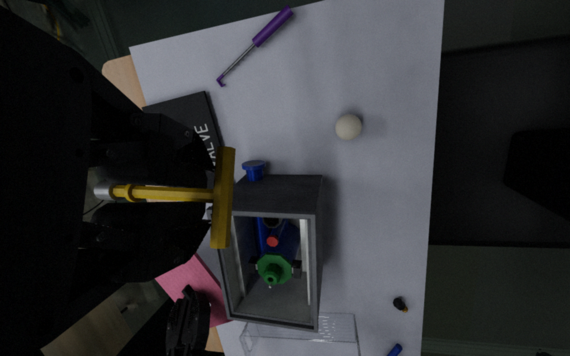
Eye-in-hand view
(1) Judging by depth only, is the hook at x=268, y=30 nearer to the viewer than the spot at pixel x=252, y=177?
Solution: yep
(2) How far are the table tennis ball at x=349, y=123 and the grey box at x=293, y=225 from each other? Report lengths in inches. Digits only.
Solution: 8.8
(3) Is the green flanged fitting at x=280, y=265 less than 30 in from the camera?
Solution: yep
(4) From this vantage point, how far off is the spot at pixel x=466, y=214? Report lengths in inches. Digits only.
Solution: 27.4
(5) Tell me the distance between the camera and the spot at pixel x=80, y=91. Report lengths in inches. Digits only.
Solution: 2.7
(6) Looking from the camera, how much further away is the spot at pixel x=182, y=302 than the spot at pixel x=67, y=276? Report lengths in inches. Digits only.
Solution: 15.2
